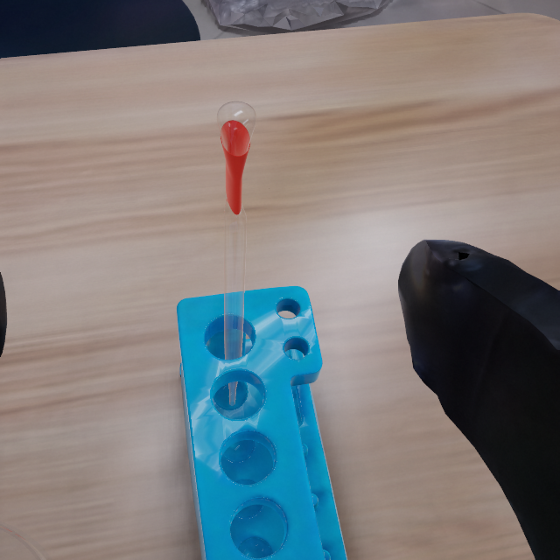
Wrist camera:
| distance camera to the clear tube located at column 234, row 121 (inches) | 6.3 |
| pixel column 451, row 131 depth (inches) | 15.5 |
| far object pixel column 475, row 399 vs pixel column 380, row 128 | pixel column 380, row 128 |
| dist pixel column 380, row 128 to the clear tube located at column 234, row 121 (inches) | 9.8 |
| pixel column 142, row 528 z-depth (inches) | 10.6 |
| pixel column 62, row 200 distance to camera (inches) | 13.9 |
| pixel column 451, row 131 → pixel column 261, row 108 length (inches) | 4.6 |
